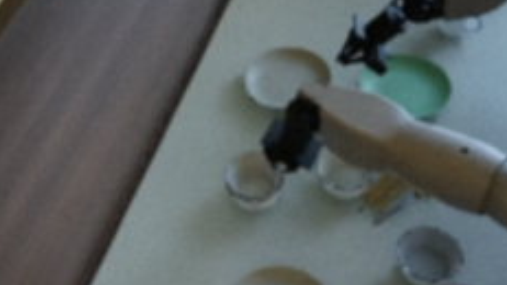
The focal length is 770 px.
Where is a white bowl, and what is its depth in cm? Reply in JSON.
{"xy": [431, 257], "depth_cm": 143.3}
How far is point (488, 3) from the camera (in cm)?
150.6
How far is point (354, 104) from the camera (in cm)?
122.2
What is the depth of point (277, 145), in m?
1.390
